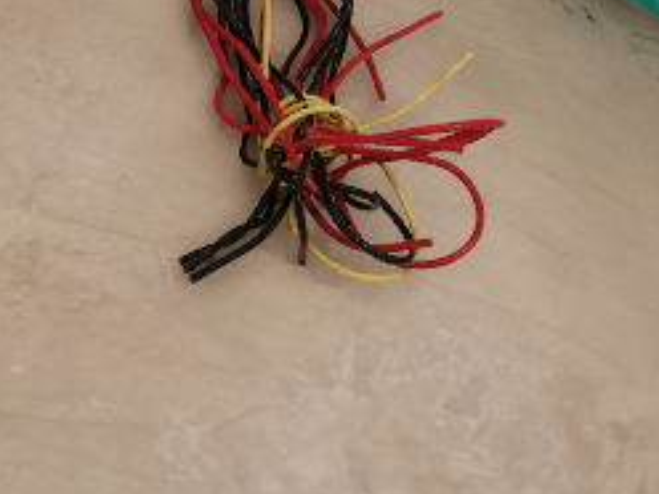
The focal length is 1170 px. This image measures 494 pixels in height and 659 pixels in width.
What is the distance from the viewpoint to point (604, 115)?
1.993 ft

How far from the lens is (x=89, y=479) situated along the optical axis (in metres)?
0.376

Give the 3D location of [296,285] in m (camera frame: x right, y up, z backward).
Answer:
(-0.012, -0.015, -0.453)

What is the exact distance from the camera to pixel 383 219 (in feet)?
1.615

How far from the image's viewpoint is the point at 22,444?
0.373 metres

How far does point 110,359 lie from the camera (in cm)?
40.1

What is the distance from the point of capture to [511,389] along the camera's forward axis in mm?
475

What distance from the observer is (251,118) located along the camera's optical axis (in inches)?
18.95

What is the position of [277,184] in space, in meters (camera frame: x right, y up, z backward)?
(-0.019, 0.024, -0.452)

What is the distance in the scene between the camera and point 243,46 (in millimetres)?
475

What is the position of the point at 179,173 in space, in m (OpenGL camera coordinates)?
(-0.056, 0.028, -0.455)

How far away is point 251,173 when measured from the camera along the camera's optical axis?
1.547 feet
